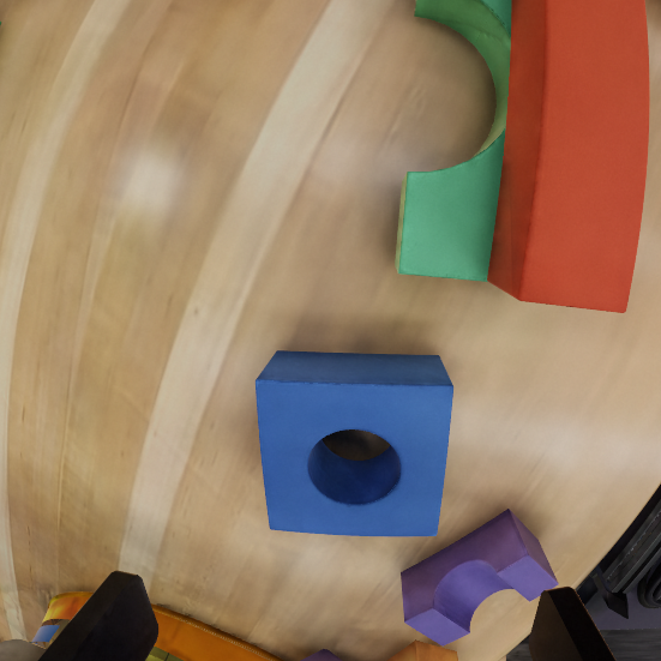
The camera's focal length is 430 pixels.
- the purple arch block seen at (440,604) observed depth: 19 centimetres
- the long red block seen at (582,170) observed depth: 10 centimetres
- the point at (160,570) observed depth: 25 centimetres
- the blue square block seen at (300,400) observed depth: 16 centimetres
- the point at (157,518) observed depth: 24 centimetres
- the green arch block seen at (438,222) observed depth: 14 centimetres
